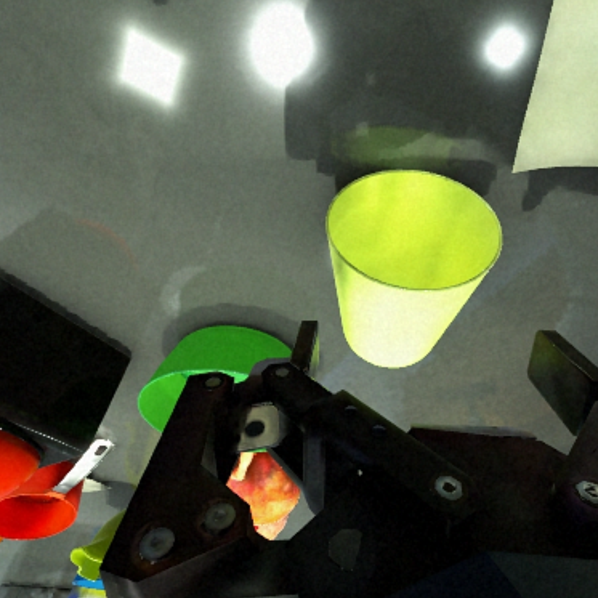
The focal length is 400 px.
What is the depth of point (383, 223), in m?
0.218
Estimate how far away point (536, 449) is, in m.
0.092
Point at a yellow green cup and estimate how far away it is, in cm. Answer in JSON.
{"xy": [387, 233], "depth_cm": 22.3}
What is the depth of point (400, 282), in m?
0.250
